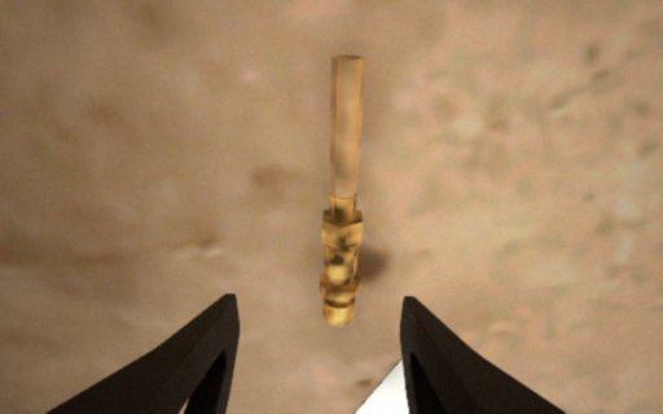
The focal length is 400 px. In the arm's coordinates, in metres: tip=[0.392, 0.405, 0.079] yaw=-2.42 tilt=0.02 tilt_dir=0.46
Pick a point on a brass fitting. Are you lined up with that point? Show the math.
Brass fitting: pixel (351, 70)
Where the gripper would land: (324, 235)
Offset right in the picture ≈ 0.008 m
Offset up in the picture ≈ 0.061 m
Picture right, in the arm's axes = (cos(yaw), sin(yaw)) = (cos(-2.42), sin(-2.42)) = (-0.751, -0.661)
Picture up, in the arm's axes = (-sin(yaw), cos(yaw)) = (0.661, -0.751)
Move = offset right · picture right + offset up · picture up = 0.008 · (-0.751, -0.661) + 0.061 · (0.661, -0.751) = (0.034, -0.051) m
Target = tip + move = (0.392, 0.405) + (0.034, -0.051) = (0.426, 0.354) m
Length of the move = √(0.034² + (-0.051)²) = 0.061 m
Lined up (within 0.02 m)? 0.061 ≥ 0.02, so no
